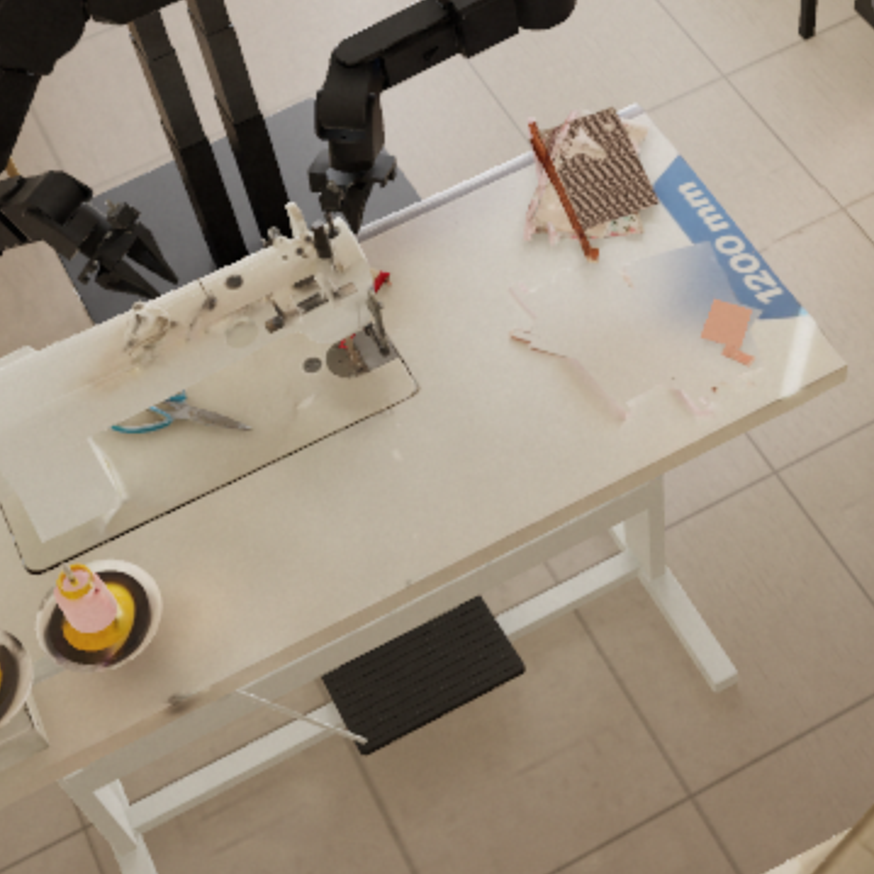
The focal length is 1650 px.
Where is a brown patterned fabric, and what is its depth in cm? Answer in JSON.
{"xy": [602, 183], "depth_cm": 222.0}
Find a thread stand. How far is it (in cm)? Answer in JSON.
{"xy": [10, 695], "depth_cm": 166.8}
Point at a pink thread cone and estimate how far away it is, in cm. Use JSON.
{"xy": [83, 624], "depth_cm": 166.0}
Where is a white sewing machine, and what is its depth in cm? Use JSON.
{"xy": [220, 339], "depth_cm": 189.2}
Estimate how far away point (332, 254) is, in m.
1.91
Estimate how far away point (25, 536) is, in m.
2.00
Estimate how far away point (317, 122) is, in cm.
206.6
